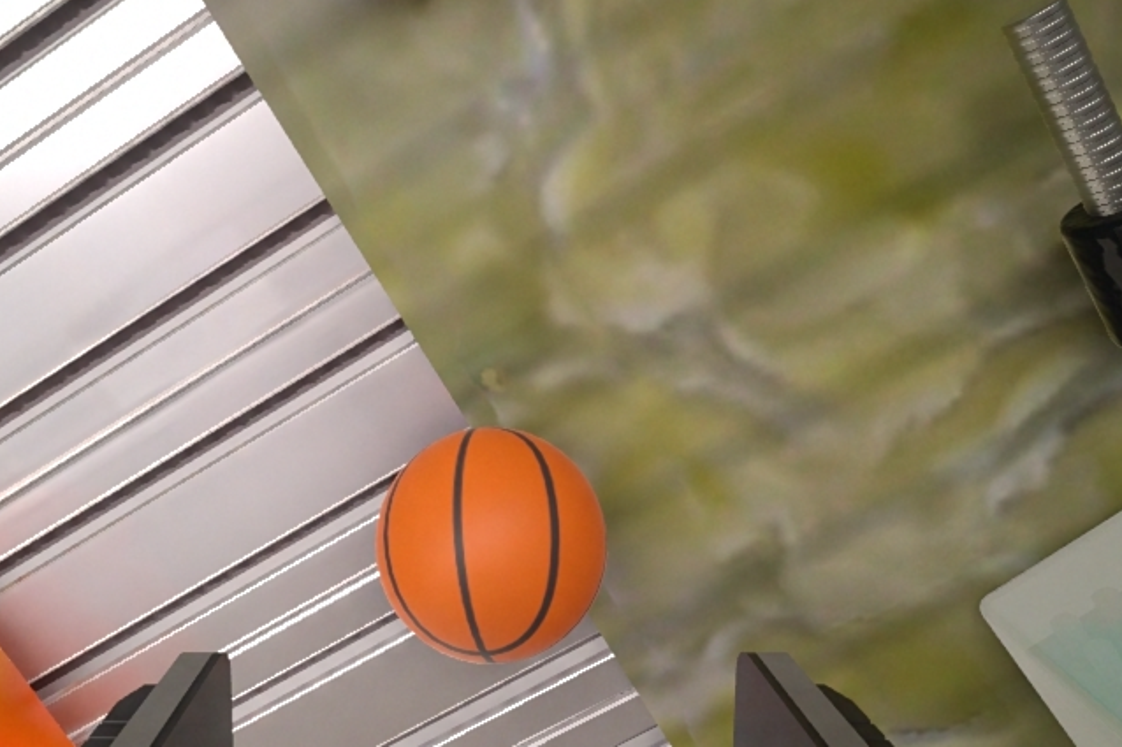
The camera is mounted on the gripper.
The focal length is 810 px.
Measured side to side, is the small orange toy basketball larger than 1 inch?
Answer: Yes
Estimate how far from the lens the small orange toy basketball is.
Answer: 7.5 inches
